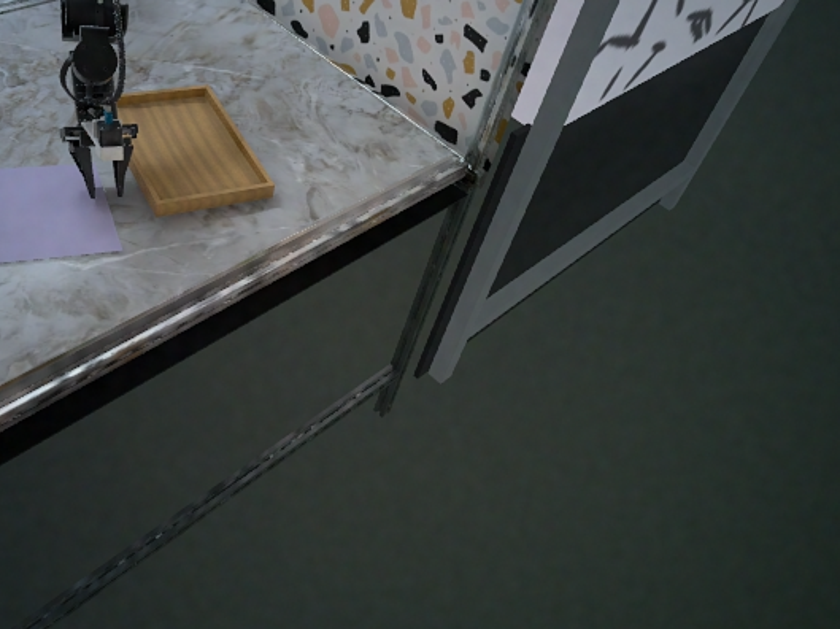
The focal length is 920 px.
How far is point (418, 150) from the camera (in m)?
1.615
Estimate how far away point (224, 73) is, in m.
1.635
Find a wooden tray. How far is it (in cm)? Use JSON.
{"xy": [180, 202], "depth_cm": 135.2}
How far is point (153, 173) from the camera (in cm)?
140.1
